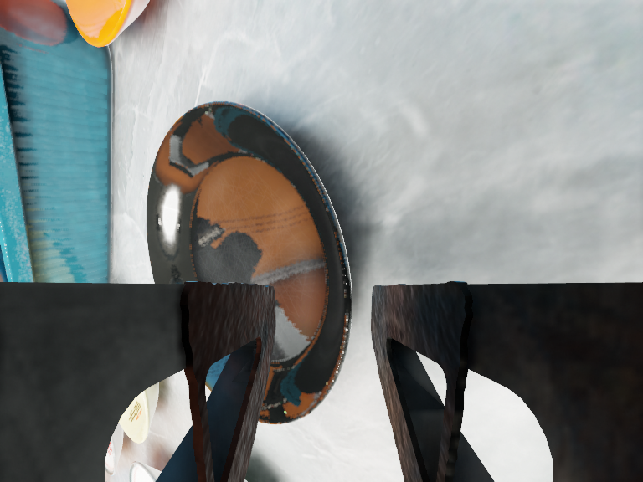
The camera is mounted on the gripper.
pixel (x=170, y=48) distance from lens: 15.8 centimeters
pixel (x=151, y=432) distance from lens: 30.2 centimeters
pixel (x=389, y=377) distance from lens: 6.0 centimeters
